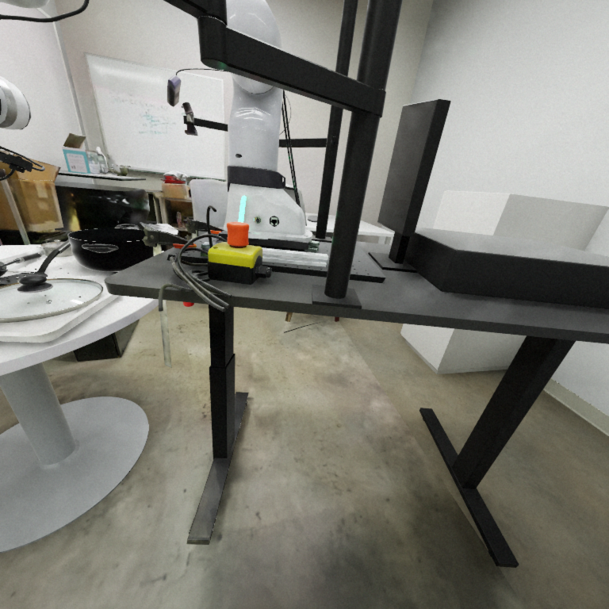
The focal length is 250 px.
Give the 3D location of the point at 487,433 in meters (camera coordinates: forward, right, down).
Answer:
(0.861, 0.631, 0.445)

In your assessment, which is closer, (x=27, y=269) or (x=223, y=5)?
(x=223, y=5)

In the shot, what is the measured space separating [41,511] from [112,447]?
0.766 feet

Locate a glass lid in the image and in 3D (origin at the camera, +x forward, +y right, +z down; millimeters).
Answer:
(24,300), at (550, -616, -10)

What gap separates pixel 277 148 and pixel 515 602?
1.402 m

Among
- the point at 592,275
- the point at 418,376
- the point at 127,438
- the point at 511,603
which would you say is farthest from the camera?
the point at 418,376

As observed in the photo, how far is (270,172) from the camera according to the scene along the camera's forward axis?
0.545 metres

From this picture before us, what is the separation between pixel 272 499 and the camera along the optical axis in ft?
2.955

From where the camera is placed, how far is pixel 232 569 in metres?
0.730

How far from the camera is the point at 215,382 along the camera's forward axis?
81.2cm

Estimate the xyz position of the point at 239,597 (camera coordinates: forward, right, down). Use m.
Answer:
(0.683, -0.179, 0.802)

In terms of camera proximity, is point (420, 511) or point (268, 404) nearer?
point (420, 511)

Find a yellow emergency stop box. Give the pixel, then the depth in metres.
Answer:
(225, 263), 0.432 metres

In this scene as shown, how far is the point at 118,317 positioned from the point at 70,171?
218.5 centimetres

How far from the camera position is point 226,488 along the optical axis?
0.920 meters

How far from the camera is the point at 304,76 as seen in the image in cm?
24.9

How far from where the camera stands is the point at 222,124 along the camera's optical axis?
100.7 cm

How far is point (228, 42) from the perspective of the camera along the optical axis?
0.681ft

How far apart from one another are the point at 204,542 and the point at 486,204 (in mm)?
1829
